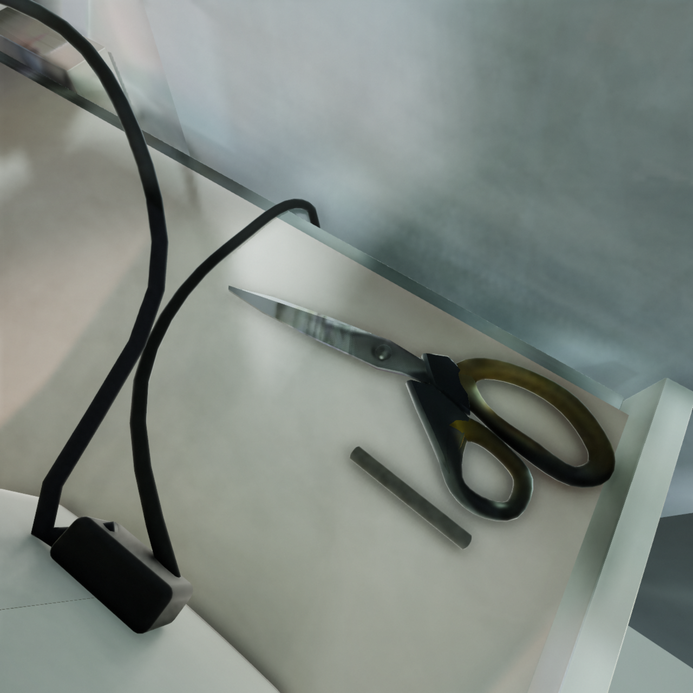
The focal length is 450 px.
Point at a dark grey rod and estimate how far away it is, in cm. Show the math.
Location: (443, 521)
Opposite edges: (352, 451), (469, 544)
Size in the image = √((469 − 352)² + (544 − 451)²) = 149 px
Physical size ≈ 6.1 cm
Depth = focal length × physical size ÷ size in the image = 450 × 6.1 ÷ 149 = 18.4 cm
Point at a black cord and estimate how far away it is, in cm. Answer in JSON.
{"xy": [44, 517], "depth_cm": 13.1}
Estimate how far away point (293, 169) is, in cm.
28.7
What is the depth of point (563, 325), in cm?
25.2
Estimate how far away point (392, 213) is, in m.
0.264
